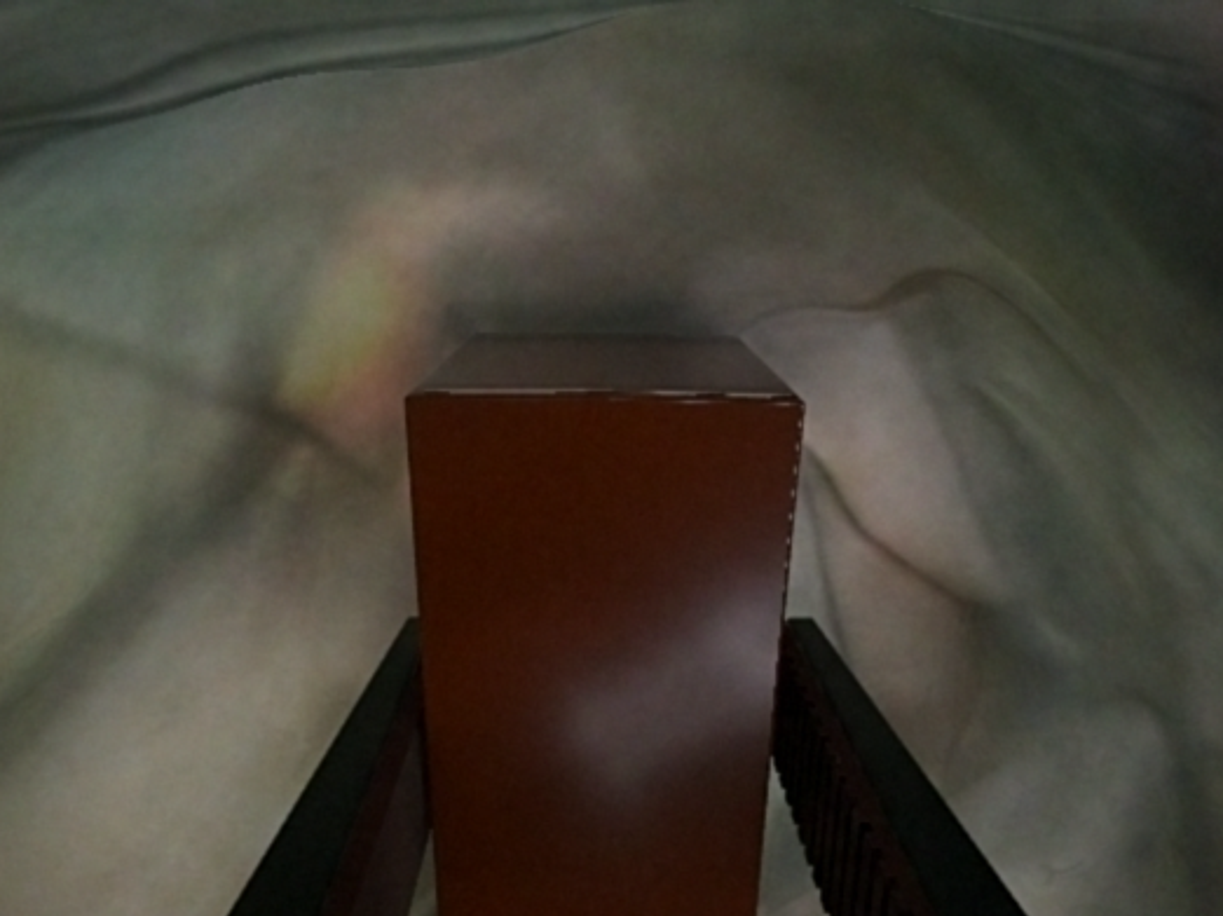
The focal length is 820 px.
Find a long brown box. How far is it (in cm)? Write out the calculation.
Location: (619, 645)
Endpoints: (419, 634), (782, 634)
Span in pixels = 782 - 419 = 363 px
Physical span ≈ 4.6 cm
Depth = focal length × physical span / span in pixels = 820 × 4.6 / 363 = 10.4 cm
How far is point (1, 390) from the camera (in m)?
0.10
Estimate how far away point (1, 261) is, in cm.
9.1
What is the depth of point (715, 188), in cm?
12.9
